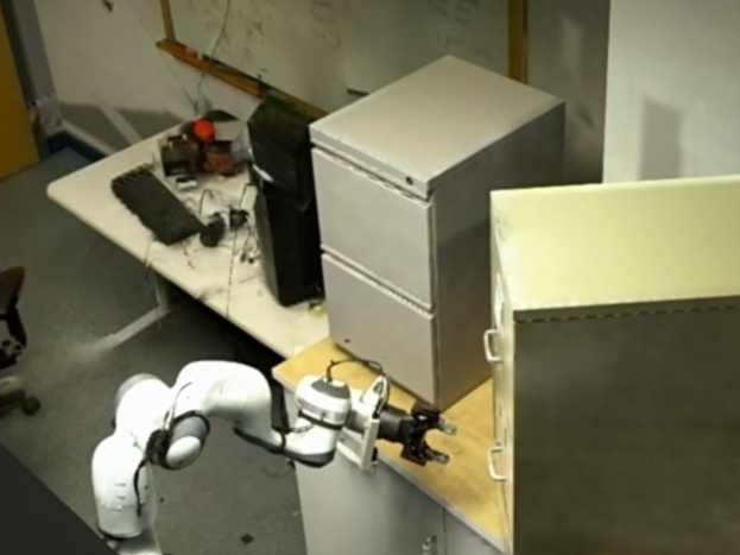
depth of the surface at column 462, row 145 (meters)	2.78
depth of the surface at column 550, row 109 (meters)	2.89
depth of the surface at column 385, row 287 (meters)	2.99
